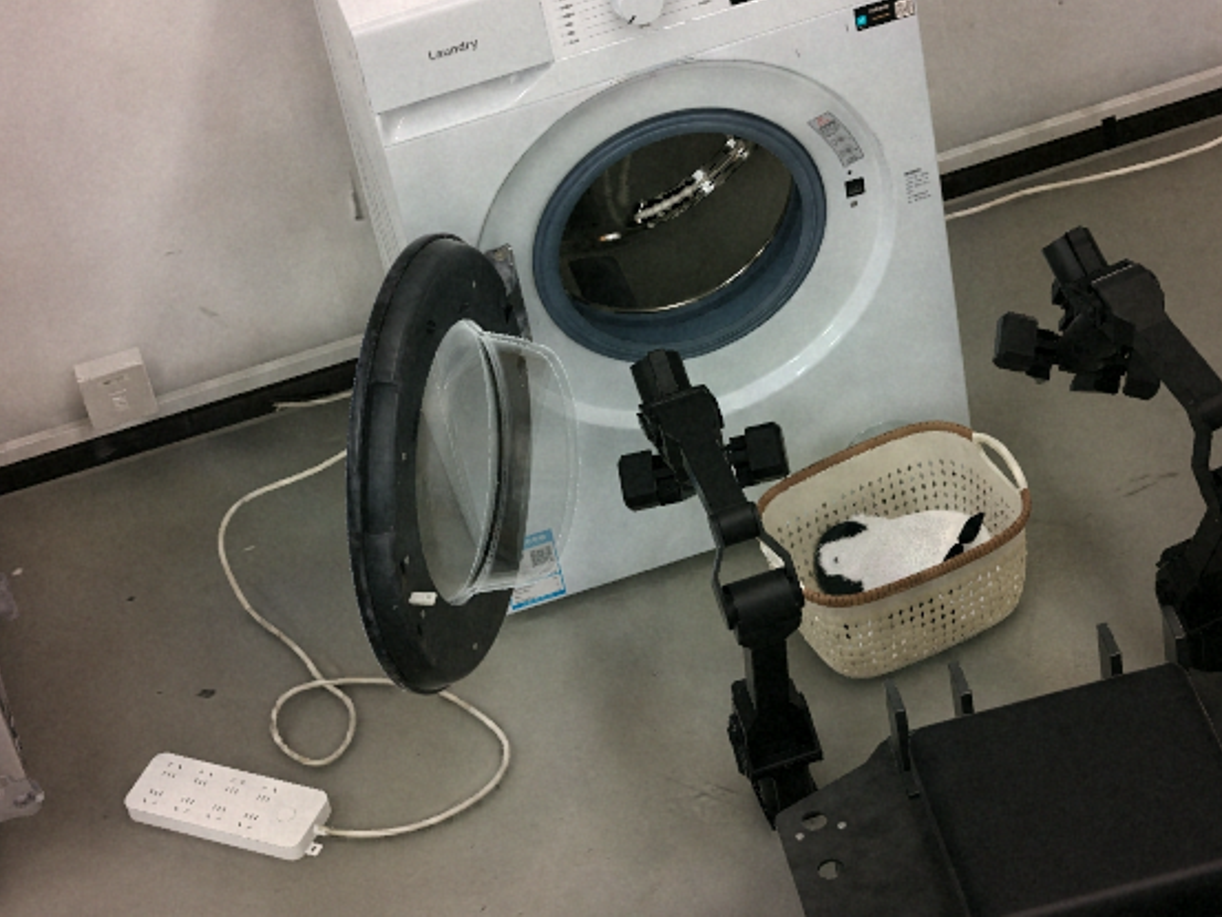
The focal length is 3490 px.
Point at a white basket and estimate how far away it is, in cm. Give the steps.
Position in the image: (820, 610)
Opposite edges: (866, 439), (949, 646)
Size in pixels = sqrt((949 - 866)^2 + (646 - 439)^2) = 223 px
Real size ≈ 26.3 cm
Distance from the camera = focal length * real size / size in pixels = 3490 * 26.3 / 223 = 411.6 cm
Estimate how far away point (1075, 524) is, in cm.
411.6
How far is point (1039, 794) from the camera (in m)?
3.495
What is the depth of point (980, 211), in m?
4.583
